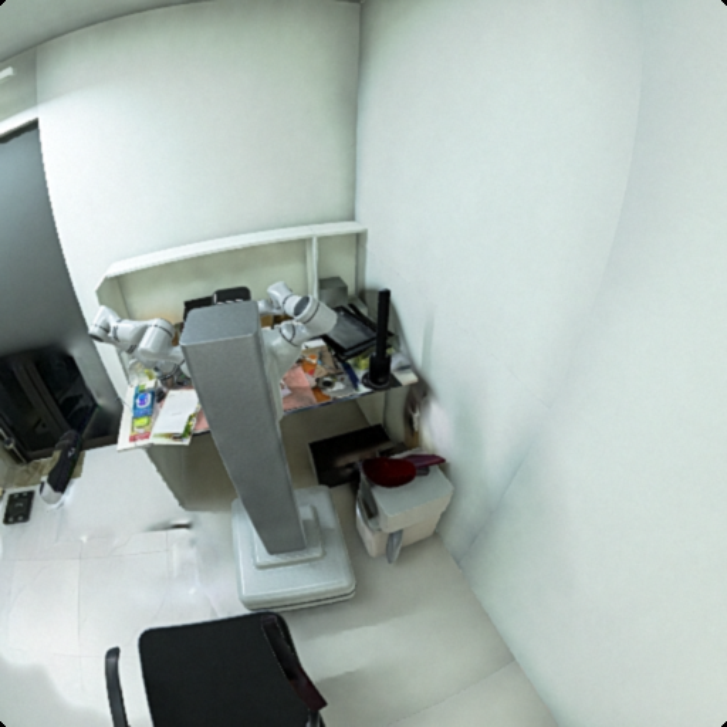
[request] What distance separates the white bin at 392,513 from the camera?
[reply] From the lens, the white bin at 392,513 is about 1.27 m away.
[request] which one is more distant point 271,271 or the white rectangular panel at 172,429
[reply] From the camera's viewpoint, the farther of point 271,271 and the white rectangular panel at 172,429 is point 271,271.
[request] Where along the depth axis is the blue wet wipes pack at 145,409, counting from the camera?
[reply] From the viewpoint of this photo, the blue wet wipes pack at 145,409 is 1.34 m away.
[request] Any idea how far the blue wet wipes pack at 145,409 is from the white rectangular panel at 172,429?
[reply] The blue wet wipes pack at 145,409 and the white rectangular panel at 172,429 are 0.21 m apart.
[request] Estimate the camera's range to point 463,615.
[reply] Measured from the camera, point 463,615 is 1.34 m away.
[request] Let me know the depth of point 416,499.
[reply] From the viewpoint of this photo, point 416,499 is 1.33 m away.
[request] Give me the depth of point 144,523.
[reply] Point 144,523 appears at a camera distance of 1.63 m.
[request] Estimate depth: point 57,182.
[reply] The range from the camera to point 57,182 is 1.09 m.
